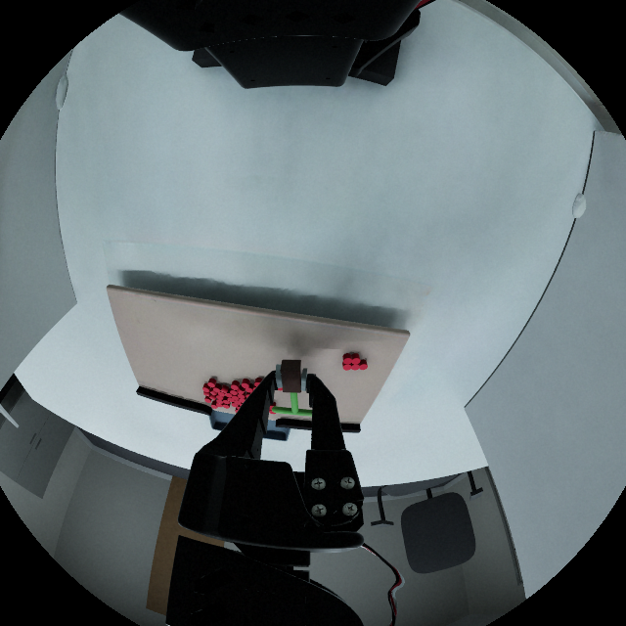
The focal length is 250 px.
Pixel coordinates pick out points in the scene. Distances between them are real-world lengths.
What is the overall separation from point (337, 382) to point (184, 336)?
11.5cm

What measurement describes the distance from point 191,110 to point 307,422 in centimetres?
24.3

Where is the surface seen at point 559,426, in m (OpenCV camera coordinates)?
(0.197, 0.091, 0.109)

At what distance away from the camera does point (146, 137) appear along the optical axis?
0.310 ft

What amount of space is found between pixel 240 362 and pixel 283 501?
11.4 cm

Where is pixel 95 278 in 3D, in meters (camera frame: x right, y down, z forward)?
(-0.175, -0.028, 0.143)

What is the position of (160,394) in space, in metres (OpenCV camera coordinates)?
(-0.139, 0.075, 0.187)

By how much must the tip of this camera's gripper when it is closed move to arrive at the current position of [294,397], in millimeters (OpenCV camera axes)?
(-10, 20, 9)

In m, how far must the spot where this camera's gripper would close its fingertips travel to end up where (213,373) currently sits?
0.077

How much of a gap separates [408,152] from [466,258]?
0.261 feet

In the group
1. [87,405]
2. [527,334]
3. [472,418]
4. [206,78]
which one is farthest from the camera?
[87,405]

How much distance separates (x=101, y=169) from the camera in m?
0.099

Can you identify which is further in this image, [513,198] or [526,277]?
[526,277]

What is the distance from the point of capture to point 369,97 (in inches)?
3.57

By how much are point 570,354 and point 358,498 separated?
200 mm

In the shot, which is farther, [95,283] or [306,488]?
[95,283]

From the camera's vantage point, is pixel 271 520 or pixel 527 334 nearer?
pixel 271 520

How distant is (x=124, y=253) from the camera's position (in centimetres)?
13.4

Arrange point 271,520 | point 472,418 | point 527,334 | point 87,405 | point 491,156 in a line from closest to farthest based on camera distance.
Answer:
1. point 271,520
2. point 491,156
3. point 527,334
4. point 472,418
5. point 87,405

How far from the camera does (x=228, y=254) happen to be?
14.0 centimetres

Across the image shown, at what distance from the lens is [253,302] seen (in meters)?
0.158

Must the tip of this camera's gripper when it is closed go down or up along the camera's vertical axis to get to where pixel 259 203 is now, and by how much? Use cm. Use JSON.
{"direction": "up", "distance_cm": 9.6}

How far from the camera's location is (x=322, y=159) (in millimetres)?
111

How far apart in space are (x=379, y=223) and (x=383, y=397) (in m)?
0.159

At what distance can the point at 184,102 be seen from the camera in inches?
3.41

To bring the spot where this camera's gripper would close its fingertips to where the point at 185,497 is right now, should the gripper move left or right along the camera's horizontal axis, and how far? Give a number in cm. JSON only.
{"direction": "left", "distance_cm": 4.4}

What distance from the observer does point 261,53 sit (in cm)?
3.7
